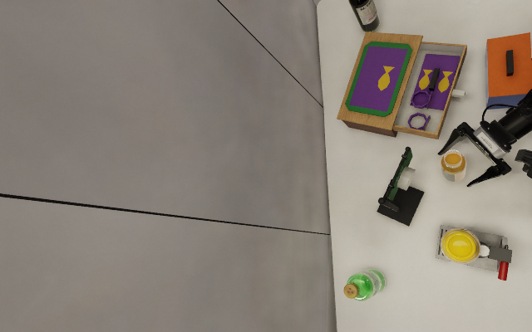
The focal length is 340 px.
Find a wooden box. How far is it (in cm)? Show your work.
Location: (384, 127)
Edges: (394, 137), (416, 34)
Size in pixels = √((416 - 394)² + (137 - 34)²) = 105 px
True size ≈ 27.6 cm
Depth = focal length × true size / size in pixels = 340 × 27.6 / 105 = 89.4 cm
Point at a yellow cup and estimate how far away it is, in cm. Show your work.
Location: (466, 248)
Edges: (460, 228), (460, 263)
Size in pixels = 263 - 228 = 35 px
True size ≈ 7.0 cm
Depth = focal length × true size / size in pixels = 340 × 7.0 / 35 = 68.0 cm
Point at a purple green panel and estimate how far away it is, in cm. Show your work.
Location: (379, 70)
Edges: (366, 113), (390, 42)
Size in pixels = √((390 - 366)² + (113 - 42)²) = 75 px
True size ≈ 20.7 cm
Depth = focal length × true size / size in pixels = 340 × 20.7 / 75 = 93.8 cm
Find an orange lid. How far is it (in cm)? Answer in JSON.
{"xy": [512, 65], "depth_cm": 78.0}
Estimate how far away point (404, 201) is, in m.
0.926
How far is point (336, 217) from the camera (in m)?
1.020
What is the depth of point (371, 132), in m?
1.016
